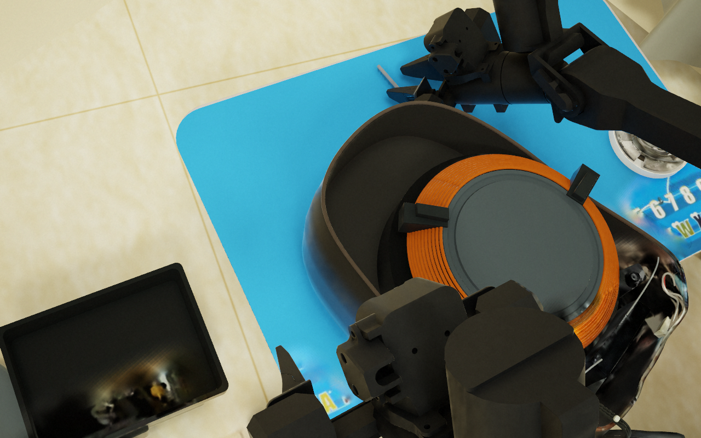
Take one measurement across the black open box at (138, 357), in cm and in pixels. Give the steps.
Physical size ≈ 22.1 cm
Edge pixels: (18, 402), (208, 332)
Apparent size = √((208 - 18)² + (402 - 332)²) = 202 px
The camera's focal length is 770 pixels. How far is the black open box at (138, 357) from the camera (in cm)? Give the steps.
Depth = focal length · physical size / apparent size = 770 · 22.1 / 202 = 84.2 cm
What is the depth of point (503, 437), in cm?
30.7
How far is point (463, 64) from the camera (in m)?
0.809
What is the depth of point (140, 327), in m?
0.944
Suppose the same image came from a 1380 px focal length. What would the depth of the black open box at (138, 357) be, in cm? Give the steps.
Depth = focal length · physical size / apparent size = 1380 · 22.1 / 202 = 151.0 cm
